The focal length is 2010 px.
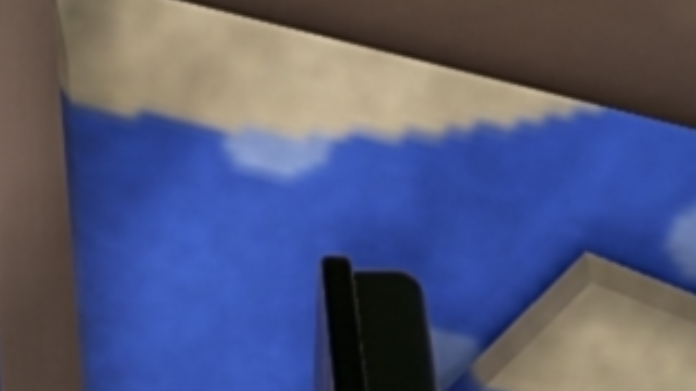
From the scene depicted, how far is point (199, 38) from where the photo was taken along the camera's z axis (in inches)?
5.97

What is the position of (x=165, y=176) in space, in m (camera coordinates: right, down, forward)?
(-0.014, -0.001, 0.157)

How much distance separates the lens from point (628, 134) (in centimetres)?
15.5

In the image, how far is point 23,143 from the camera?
167 mm

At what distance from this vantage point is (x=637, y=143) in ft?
0.509

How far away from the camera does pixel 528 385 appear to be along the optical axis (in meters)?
0.160

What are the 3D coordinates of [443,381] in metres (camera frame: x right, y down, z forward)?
(0.008, 0.015, 0.166)

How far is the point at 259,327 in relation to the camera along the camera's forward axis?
0.164m

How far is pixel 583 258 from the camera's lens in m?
0.156

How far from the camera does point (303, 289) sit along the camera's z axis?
0.162m

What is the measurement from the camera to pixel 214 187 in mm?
157
